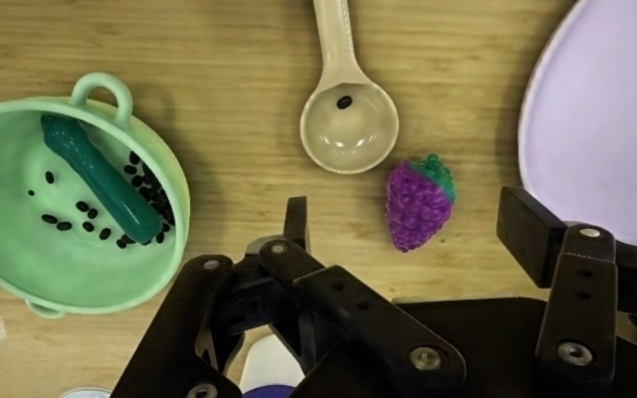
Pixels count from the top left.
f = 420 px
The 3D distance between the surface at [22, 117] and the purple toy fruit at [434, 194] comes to 283mm.
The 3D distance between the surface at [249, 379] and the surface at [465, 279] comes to 201mm.
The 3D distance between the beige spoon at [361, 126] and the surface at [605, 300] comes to 228mm.
